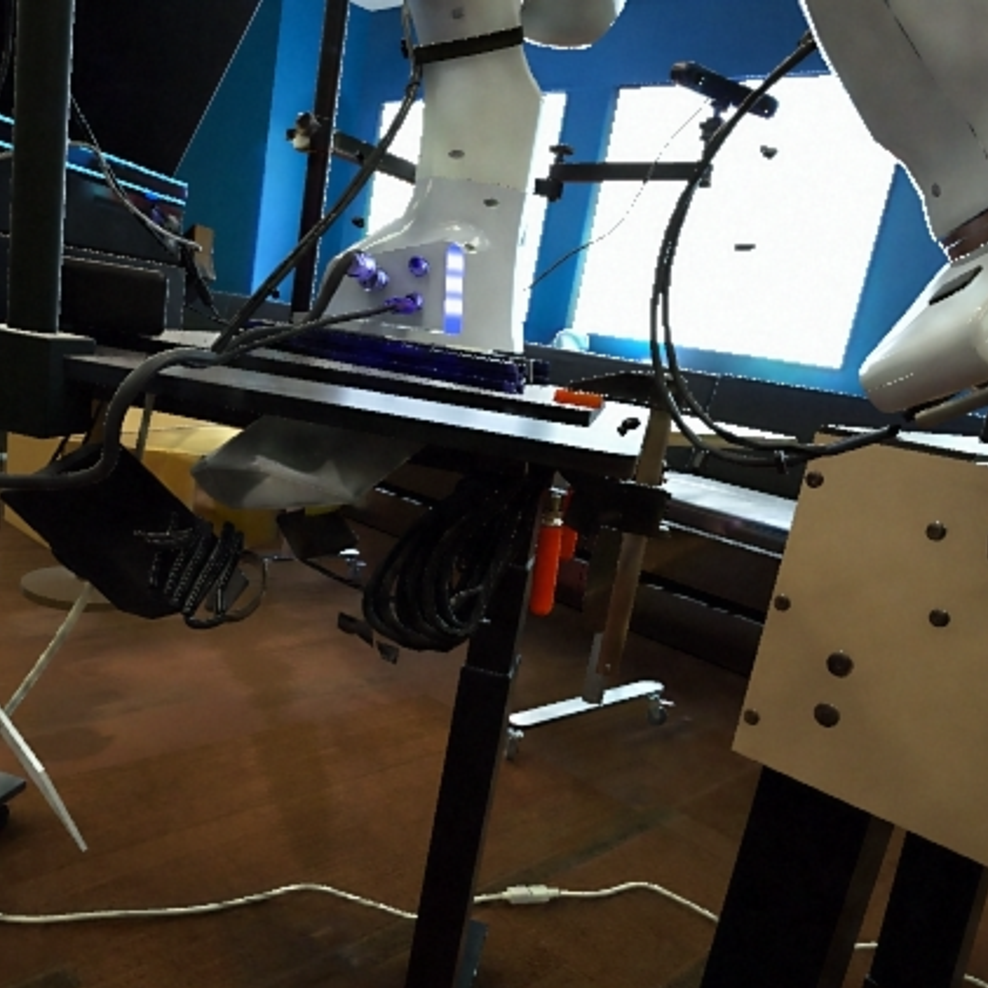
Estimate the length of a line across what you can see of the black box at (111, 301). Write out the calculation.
Physical size ≈ 4.9 cm
Endpoints: (108, 330), (117, 265)
Apparent size = √((117 - 108)² + (330 - 265)²) = 66 px
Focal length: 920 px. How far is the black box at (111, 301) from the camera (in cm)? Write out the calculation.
Depth = focal length · physical size / apparent size = 920 · 4.9 / 66 = 68.3 cm
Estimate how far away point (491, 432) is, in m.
0.583
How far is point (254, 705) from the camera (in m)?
2.079
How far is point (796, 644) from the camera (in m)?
0.785
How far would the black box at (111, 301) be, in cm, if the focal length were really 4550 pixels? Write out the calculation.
Depth = focal length · physical size / apparent size = 4550 · 4.9 / 66 = 337.8 cm
